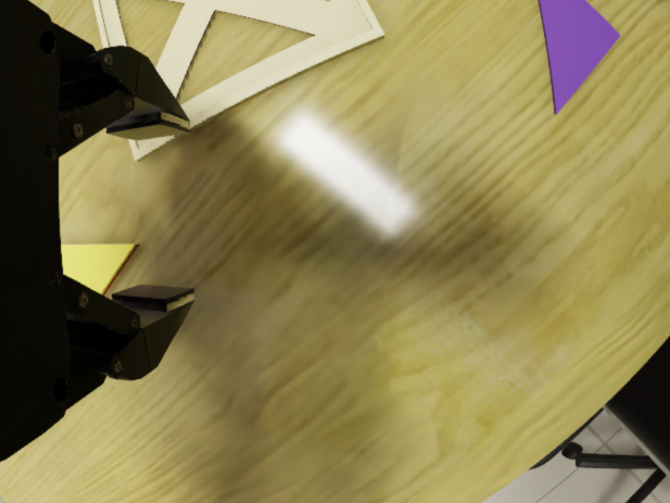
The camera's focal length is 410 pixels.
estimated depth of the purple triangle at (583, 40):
146 mm.
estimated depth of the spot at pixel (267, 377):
186 mm.
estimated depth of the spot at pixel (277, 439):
190 mm.
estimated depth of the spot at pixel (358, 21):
159 mm.
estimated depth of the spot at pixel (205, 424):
195 mm.
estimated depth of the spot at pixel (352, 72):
165 mm.
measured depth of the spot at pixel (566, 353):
166 mm.
